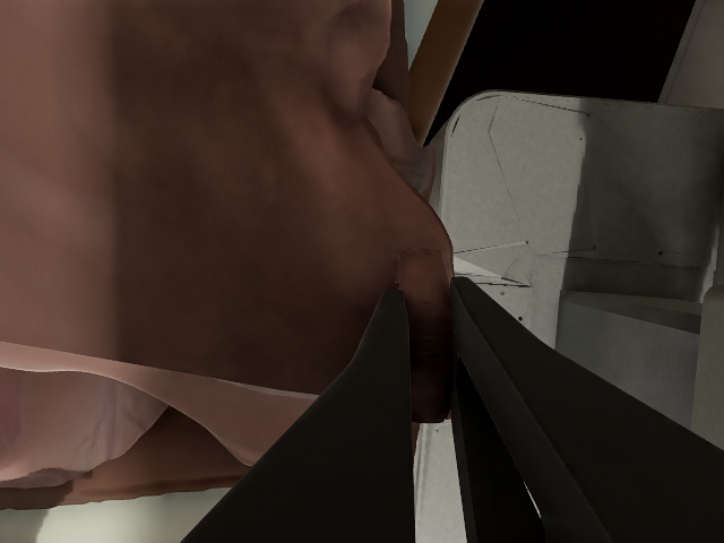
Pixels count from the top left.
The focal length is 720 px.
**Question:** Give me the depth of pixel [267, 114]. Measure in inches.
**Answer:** Approx. 5.1 in.

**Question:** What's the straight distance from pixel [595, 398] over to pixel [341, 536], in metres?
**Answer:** Approx. 0.033 m.

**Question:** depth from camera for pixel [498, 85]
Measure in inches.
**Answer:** Approx. 37.1 in.

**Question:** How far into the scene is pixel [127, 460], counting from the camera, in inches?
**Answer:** Approx. 7.3 in.

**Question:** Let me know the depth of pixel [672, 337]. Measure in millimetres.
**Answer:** Approx. 460 mm.

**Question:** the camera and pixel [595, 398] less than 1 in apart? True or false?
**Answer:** False.

